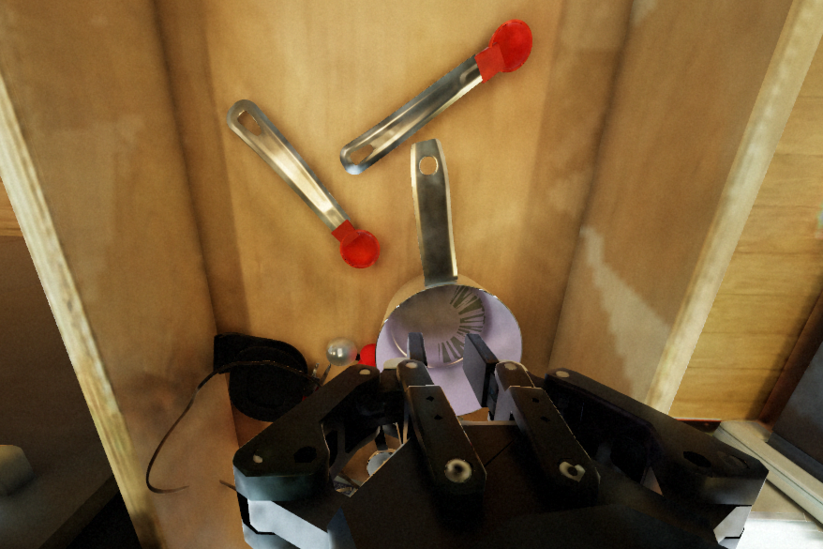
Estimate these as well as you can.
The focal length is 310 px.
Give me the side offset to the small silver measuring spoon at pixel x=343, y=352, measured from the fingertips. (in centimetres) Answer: 6.1 centimetres left
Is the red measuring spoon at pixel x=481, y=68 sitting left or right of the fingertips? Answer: Right
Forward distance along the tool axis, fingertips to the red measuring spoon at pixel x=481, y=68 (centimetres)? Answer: About 2.7 centimetres
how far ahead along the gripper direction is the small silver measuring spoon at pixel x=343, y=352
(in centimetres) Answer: About 4.3 centimetres
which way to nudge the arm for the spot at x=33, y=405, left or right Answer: Left
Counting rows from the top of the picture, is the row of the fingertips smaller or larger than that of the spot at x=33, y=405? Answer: Smaller
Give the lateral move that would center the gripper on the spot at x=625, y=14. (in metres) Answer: 0.092 metres right
